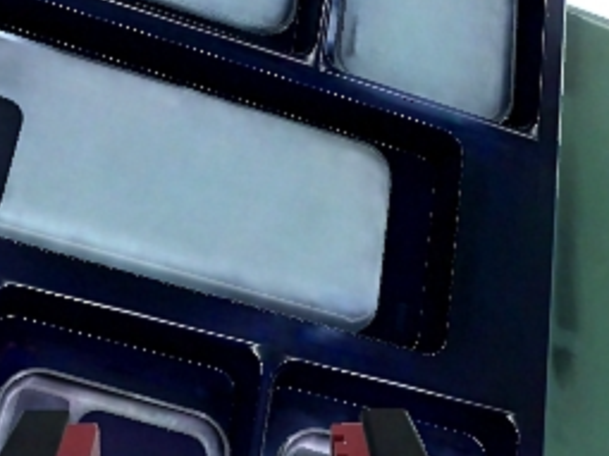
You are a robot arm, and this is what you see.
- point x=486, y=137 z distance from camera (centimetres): 32
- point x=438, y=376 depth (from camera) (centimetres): 29
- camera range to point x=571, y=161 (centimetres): 39
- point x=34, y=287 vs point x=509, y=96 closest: point x=34, y=287
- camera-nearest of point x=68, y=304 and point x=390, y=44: point x=68, y=304
